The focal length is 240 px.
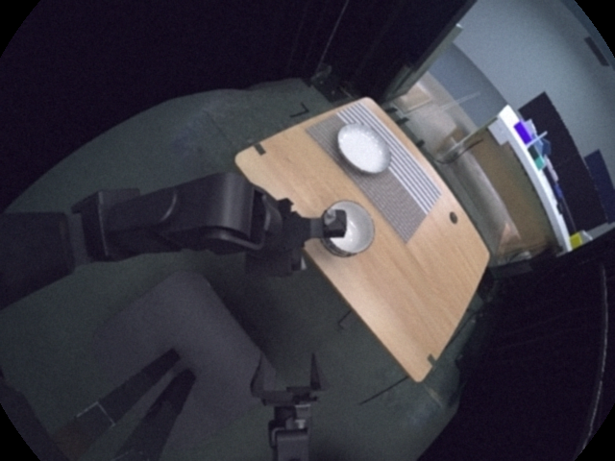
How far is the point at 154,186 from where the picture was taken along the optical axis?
3.659 feet

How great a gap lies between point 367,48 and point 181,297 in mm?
1836

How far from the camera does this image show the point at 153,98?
3.812 ft

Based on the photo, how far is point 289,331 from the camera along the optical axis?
1.120 meters

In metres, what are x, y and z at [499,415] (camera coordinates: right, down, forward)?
(1.179, 1.137, 0.843)

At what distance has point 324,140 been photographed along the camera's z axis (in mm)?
674

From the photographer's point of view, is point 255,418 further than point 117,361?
Yes

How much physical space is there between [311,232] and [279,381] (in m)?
1.058

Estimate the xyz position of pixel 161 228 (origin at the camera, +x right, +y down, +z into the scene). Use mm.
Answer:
(-150, -2, 221)

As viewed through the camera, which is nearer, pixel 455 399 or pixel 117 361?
pixel 117 361

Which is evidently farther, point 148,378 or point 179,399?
point 179,399

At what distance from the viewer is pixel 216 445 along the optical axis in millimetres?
813

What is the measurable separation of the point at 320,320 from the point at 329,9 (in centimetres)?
185.6

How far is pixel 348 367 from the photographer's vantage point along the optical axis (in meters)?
1.145

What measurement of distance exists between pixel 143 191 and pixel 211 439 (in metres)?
1.332

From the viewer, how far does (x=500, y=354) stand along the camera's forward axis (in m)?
1.250

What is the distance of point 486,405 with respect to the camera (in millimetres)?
990
